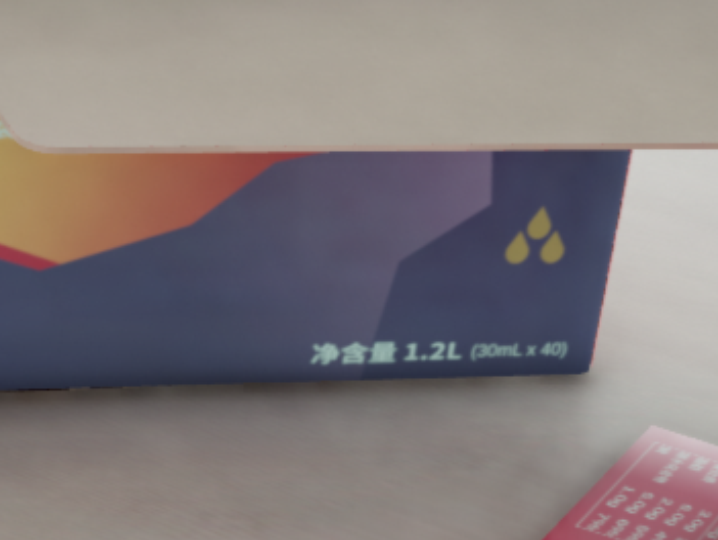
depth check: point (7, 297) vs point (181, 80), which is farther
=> point (7, 297)
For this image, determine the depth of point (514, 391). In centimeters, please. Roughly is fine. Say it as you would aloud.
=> one hundred centimetres
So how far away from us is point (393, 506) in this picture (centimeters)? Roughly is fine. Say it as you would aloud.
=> ninety-three centimetres
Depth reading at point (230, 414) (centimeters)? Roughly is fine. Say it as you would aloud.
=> ninety-seven centimetres
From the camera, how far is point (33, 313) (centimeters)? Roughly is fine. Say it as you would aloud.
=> ninety-five centimetres
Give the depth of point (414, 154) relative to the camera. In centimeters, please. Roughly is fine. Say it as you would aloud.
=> ninety-seven centimetres
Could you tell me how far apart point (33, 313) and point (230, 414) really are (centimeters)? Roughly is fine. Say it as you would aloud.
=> six centimetres
